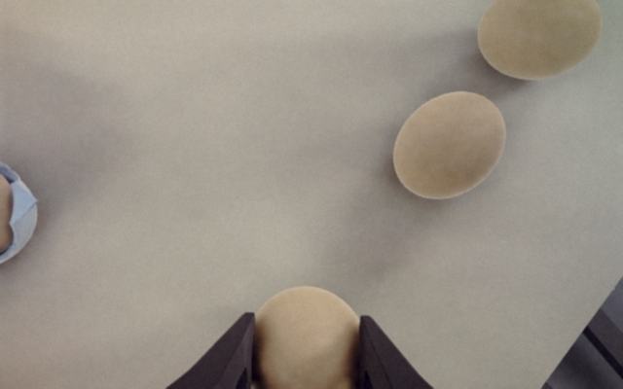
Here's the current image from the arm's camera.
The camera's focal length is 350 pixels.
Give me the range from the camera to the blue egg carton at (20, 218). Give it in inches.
5.1 inches
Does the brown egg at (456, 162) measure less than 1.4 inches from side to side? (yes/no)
no
